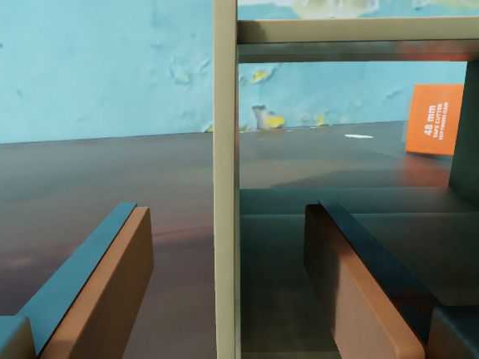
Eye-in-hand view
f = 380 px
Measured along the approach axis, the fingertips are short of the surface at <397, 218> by 10.5 centimetres.
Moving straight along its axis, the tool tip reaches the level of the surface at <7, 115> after 35.0 centimetres.
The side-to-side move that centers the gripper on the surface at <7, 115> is 24.1 centimetres to the left.
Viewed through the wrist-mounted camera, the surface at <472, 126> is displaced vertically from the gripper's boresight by 0.4 centimetres up.
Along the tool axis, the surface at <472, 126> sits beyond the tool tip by 13.9 centimetres.
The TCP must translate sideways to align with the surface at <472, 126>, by 14.5 centimetres to the right.
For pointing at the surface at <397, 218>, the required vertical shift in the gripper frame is down.
